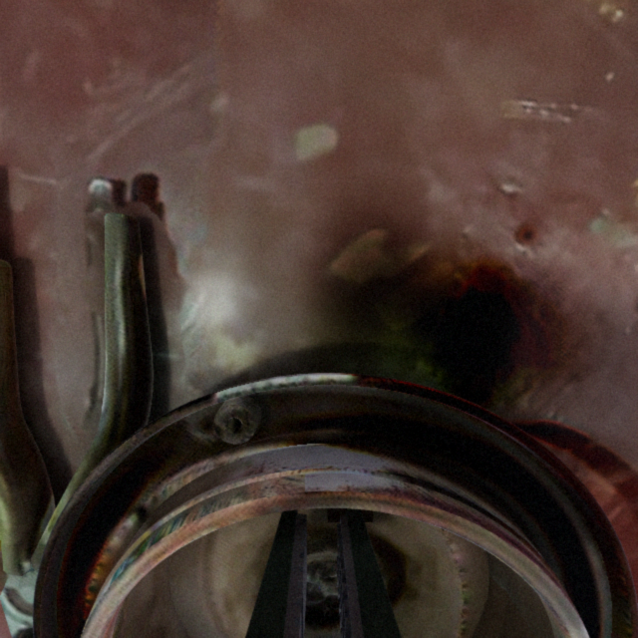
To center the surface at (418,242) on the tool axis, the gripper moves 34 mm to the right and 100 mm up.
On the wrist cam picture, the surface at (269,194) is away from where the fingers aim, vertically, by 116 mm up.
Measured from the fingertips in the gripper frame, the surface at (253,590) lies 28 mm to the left, 40 mm down and 30 mm forward.
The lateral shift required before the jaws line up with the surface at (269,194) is 18 mm to the left.
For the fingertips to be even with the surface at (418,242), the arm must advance 13 mm.
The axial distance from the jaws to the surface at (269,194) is 12 mm.
